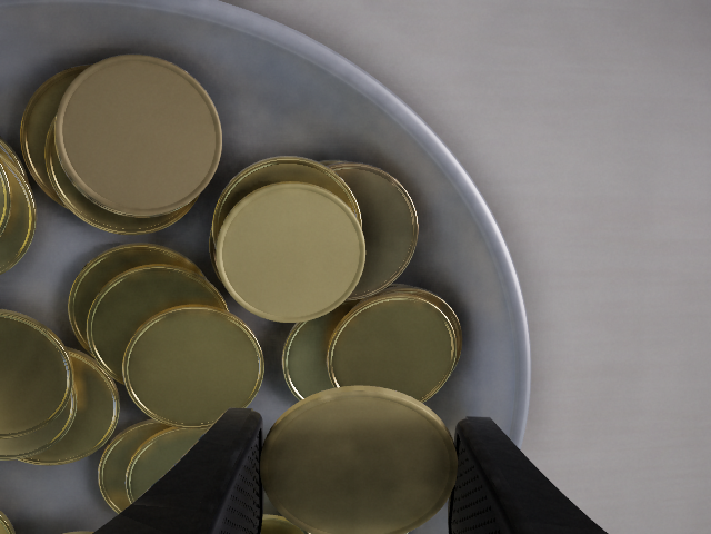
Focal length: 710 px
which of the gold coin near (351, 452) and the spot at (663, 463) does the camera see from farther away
That's the spot at (663, 463).
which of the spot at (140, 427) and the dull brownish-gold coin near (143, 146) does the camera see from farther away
That's the spot at (140, 427).
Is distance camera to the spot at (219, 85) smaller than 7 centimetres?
No.
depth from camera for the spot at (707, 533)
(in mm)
About 237 millimetres from the camera.
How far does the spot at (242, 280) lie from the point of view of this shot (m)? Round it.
The depth is 0.16 metres.
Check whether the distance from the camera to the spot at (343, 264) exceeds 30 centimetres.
No.
